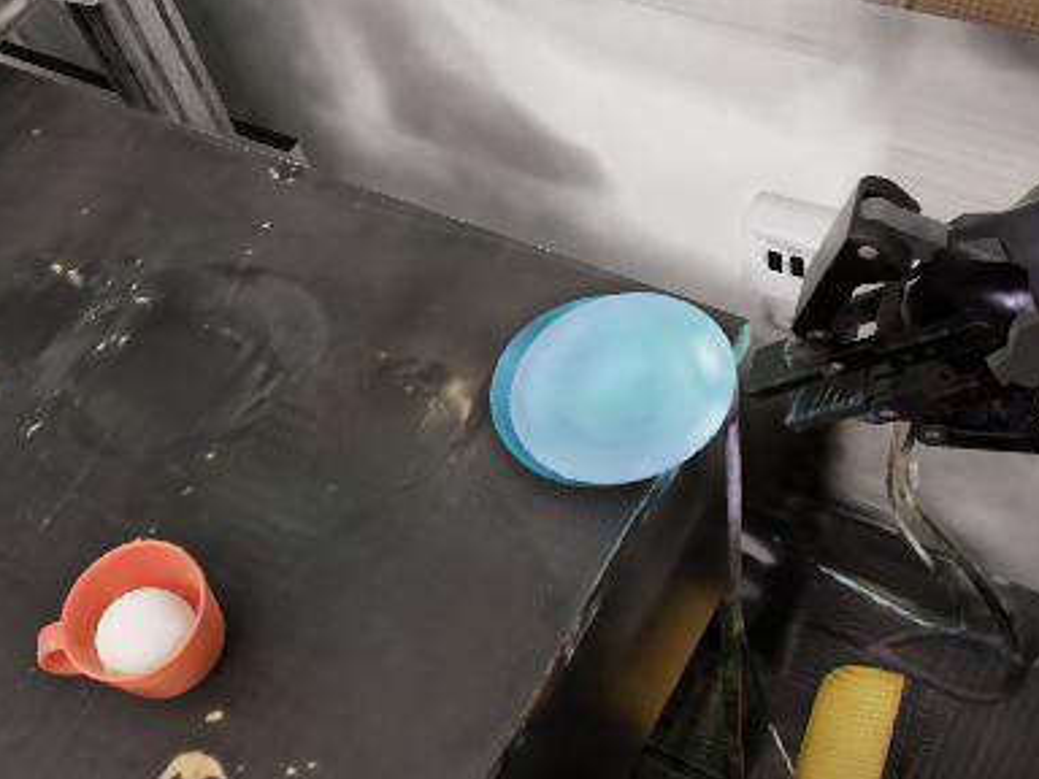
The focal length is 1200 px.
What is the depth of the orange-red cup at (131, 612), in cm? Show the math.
Real span ≈ 6.3 cm
Edge pixels: (68, 596), (224, 637)
Span in pixels = √((224 − 68)² + (637 − 596)²) = 161 px
Distance from the camera = focal length × real span / span in pixels = 1200 × 6.3 / 161 = 47.0 cm
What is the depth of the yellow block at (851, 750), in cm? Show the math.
Real span ≈ 8.6 cm
Edge pixels: (803, 739), (898, 762)
Span in pixels = √((898 − 803)² + (762 − 739)²) = 98 px
Distance from the camera = focal length × real span / span in pixels = 1200 × 8.6 / 98 = 105.3 cm
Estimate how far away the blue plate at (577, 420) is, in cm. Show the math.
Real span ≈ 9.9 cm
Edge pixels: (519, 440), (724, 337)
Span in pixels = √((724 − 519)² + (440 − 337)²) = 229 px
Distance from the camera = focal length × real span / span in pixels = 1200 × 9.9 / 229 = 51.9 cm
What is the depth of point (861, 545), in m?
1.252
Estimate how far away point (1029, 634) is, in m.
1.205
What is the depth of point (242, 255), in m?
0.612
